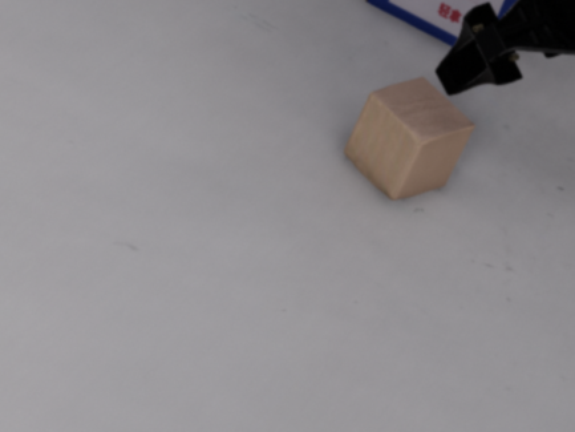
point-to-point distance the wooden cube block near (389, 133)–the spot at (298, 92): 0.11 meters
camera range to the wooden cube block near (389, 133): 1.36 meters
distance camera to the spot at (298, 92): 1.44 meters
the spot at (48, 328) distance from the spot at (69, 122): 0.21 meters
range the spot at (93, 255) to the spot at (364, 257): 0.20 meters
